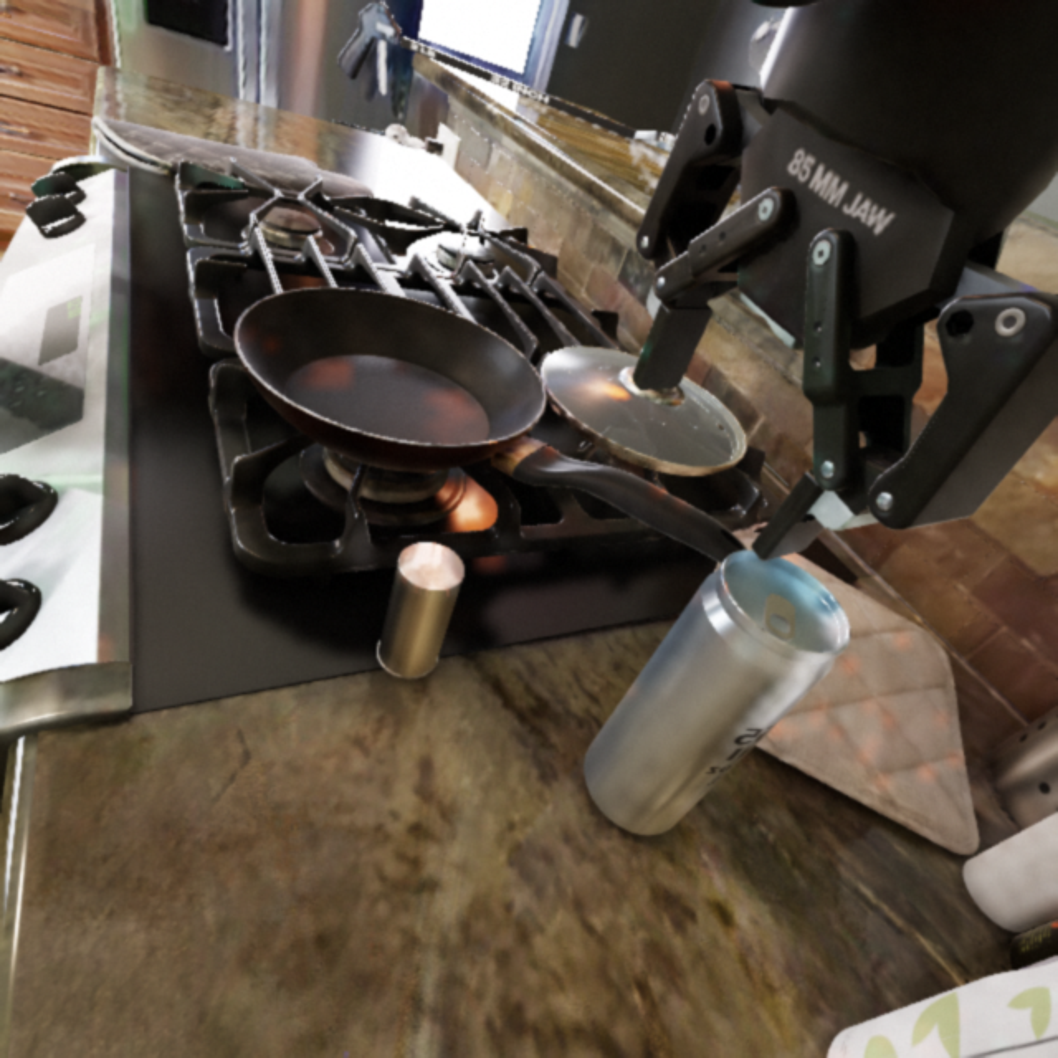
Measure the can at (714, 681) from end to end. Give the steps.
Actual size ≈ 15.4 cm
Opposite edges: (598, 807), (813, 576)
Size in the image = √((813 − 598)² + (807 − 576)²) = 316 px
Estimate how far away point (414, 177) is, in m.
1.160
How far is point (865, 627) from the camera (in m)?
0.486
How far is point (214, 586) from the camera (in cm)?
34.5
